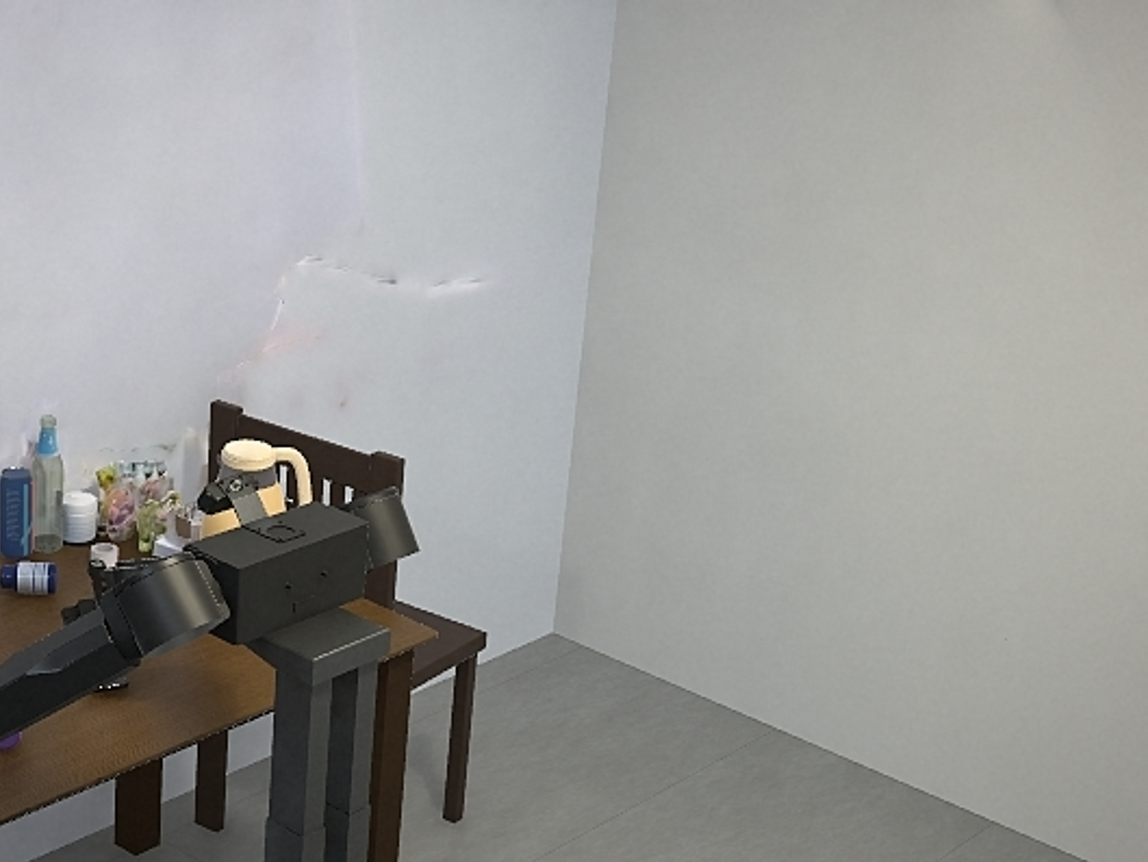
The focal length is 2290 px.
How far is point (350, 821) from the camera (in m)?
3.312
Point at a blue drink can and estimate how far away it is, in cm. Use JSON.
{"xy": [16, 530], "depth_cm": 435.8}
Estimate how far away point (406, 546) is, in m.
3.352
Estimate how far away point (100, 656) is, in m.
3.083
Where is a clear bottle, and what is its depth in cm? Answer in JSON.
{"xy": [48, 489], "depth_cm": 437.0}
